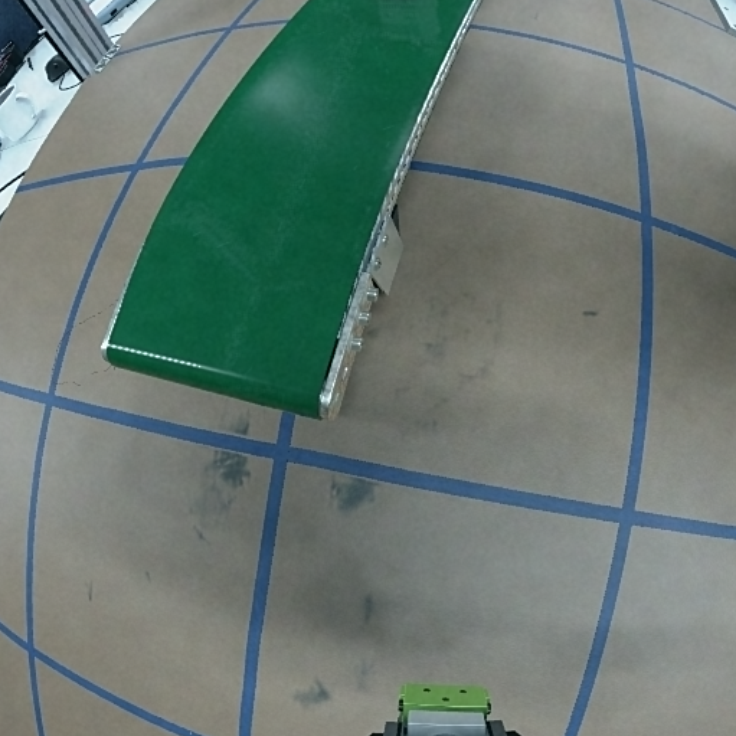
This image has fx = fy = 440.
Input: Camera-to-spot at pixel (555, 699) range?
[A] 218 mm [B] 128 mm
Output: A
Input: From where this photo was taken, how far away is the green conveyor belt near (307, 169)?
[A] 166 mm [B] 264 mm [C] 420 mm
Output: B
Input: whats closer to the camera the spot at pixel (187, 77) or the spot at pixel (454, 424)
[A] the spot at pixel (187, 77) [B] the spot at pixel (454, 424)
Output: B
Input: Please determine how far apart the push button switch near (458, 716) and the green conveyor belt near (307, 169) are.
[A] 302 mm [B] 141 mm
Output: A
Input: Compute the norm of the vector from the spot at pixel (555, 699) to the spot at pixel (454, 424).
[A] 46 mm [B] 76 mm [C] 208 mm [D] 125 mm
Output: C
Input: Estimate how far the spot at pixel (503, 311) lies from the spot at pixel (257, 64) in the physical scene.
[A] 590 mm [B] 286 mm
Output: B
Input: The spot at pixel (340, 127) and the spot at pixel (572, 18): distance?
[A] 642 mm [B] 149 mm [C] 394 mm [D] 242 mm
Output: C
Input: Need the camera-distance difference: the spot at pixel (572, 18) minus the push button switch near (458, 716).
[A] 261 mm [B] 174 mm
Output: A
